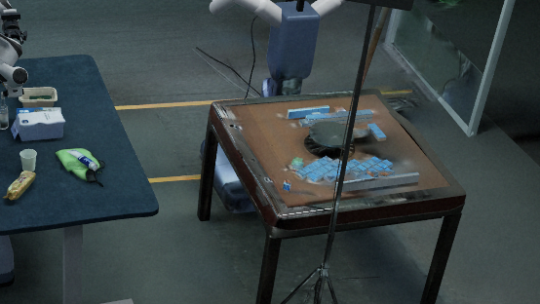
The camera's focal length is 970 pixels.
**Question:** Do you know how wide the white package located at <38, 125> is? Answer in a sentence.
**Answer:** For the white package located at <38, 125>, the width is 0.13 meters.

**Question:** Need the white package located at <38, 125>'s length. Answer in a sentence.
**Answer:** Based on the photo, the length of the white package located at <38, 125> is estimated at 0.26 meters.

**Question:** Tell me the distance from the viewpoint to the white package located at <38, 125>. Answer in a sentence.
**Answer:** The white package located at <38, 125> is at a depth of 4.51 meters.

